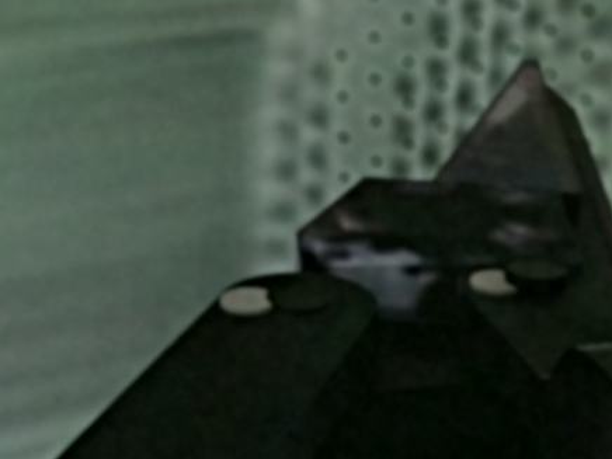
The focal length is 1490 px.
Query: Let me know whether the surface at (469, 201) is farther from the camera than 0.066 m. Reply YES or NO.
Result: YES.
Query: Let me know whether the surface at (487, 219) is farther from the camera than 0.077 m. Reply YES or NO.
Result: YES.
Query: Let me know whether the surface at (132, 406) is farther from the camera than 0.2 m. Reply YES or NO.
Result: NO.
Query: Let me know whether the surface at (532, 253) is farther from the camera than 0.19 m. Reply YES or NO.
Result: NO.
